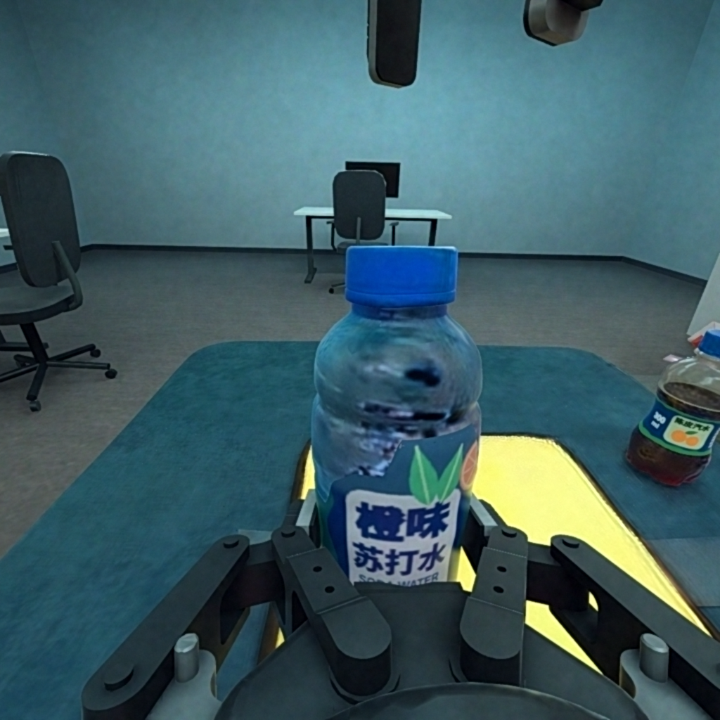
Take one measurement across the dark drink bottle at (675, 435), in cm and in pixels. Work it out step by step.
Real span ≈ 13.0 cm
Edges: (654, 478), (716, 357)
Span in pixels = √((716 - 654)² + (478 - 357)²) = 136 px
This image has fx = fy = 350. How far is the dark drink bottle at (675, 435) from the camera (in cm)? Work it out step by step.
Distance from the camera = focal length · real span / span in pixels = 350 · 13.0 / 136 = 33.5 cm
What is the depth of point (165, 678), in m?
0.076
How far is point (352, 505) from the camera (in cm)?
12.3
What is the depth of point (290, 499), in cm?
31.9
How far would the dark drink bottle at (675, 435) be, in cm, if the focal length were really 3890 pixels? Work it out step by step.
Distance from the camera = focal length · real span / span in pixels = 3890 · 13.0 / 136 = 371.8 cm
